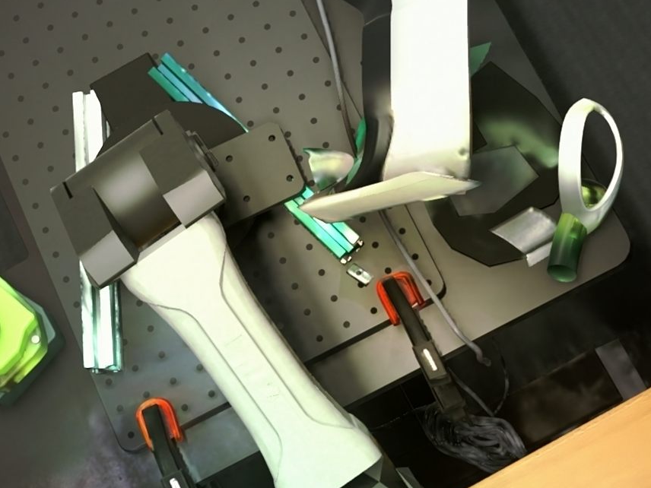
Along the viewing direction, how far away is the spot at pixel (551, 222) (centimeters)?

Approximately 143 cm

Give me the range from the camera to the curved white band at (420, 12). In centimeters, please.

Approximately 128 cm

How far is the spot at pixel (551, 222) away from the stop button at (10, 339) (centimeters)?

Approximately 46 cm

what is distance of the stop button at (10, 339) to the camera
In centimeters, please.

Approximately 144 cm

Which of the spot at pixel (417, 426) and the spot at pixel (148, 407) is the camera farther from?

The spot at pixel (417, 426)

